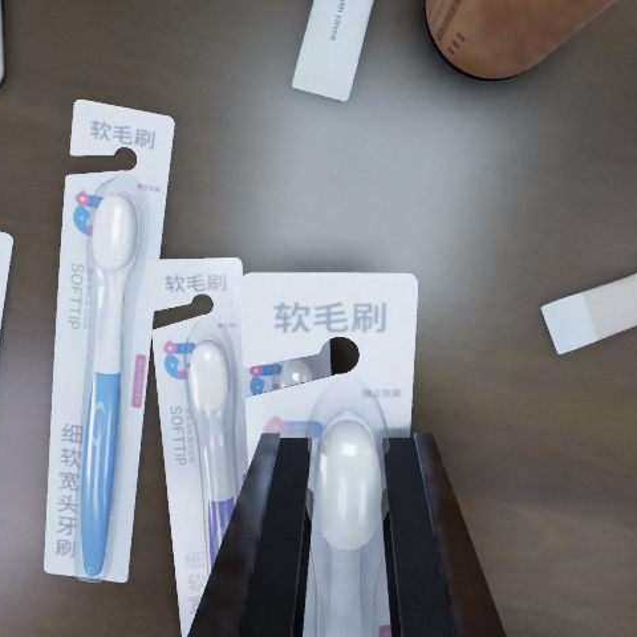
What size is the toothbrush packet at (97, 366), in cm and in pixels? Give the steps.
Real size ≈ 21.6 cm
Opposite edges: (76, 577), (124, 107)
Size in pixels = √((124 - 76)² + (577 - 107)²) = 472 px
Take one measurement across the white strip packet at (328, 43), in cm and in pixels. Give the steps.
Real size ≈ 2.3 cm
Opposite edges: (304, 37), (360, 51)
Size in pixels = √((360 - 304)² + (51 - 37)²) = 58 px
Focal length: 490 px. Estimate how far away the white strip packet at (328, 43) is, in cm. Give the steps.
Depth = focal length · real size / size in pixels = 490 · 2.3 / 58 = 19.4 cm
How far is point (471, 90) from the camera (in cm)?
20.3
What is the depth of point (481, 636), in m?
0.072
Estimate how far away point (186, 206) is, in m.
0.211
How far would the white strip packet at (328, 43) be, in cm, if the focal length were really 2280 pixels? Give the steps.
Depth = focal length · real size / size in pixels = 2280 · 2.3 / 58 = 90.4 cm
